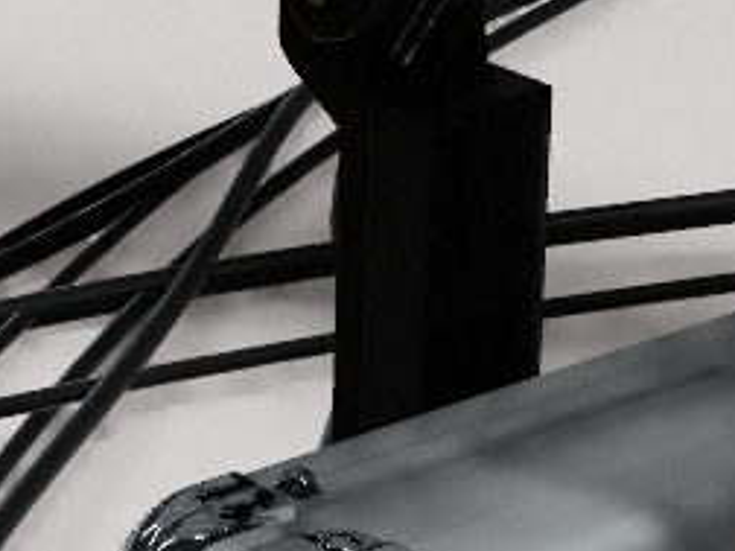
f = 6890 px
**Depth of the spot at (x=144, y=444) from the viewer? No need to be exact.**
Roughly 5 ft from the viewpoint.

**Depth of the spot at (x=643, y=48) from the viewer? No need to be exact.**
Roughly 6 ft from the viewpoint.

**Depth of the spot at (x=538, y=249) from the viewer? No need to be exact.**
Roughly 3 ft from the viewpoint.

**Depth of the spot at (x=482, y=316) from the viewer? No need to be exact.**
Roughly 3 ft from the viewpoint.

**Depth of the spot at (x=576, y=287) from the viewer? No need to be exact.**
Roughly 5 ft from the viewpoint.

**Depth of the spot at (x=176, y=400) from the viewer? No need to be exact.**
Roughly 5 ft from the viewpoint.

